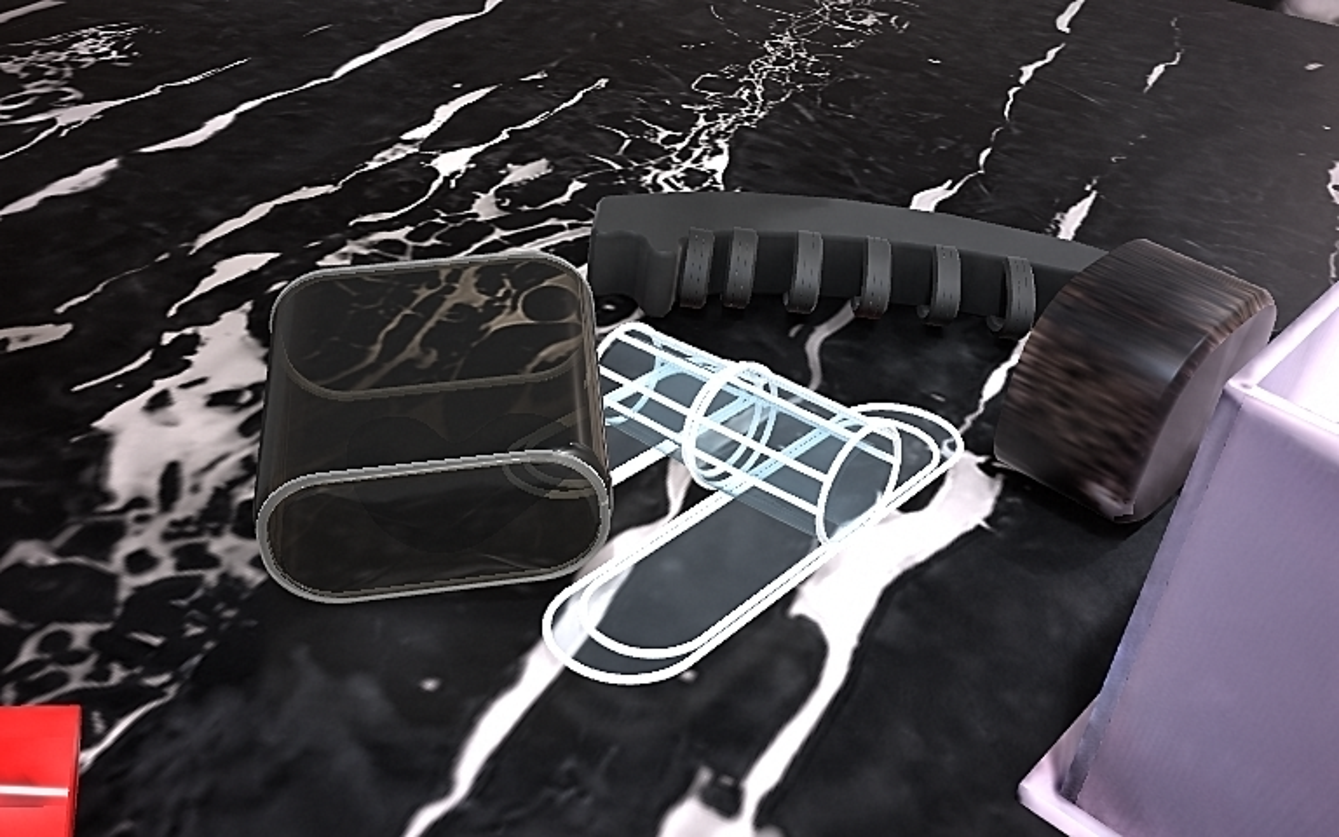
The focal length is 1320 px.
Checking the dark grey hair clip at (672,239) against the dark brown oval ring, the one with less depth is the dark brown oval ring.
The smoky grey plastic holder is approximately 1.7 inches in width.
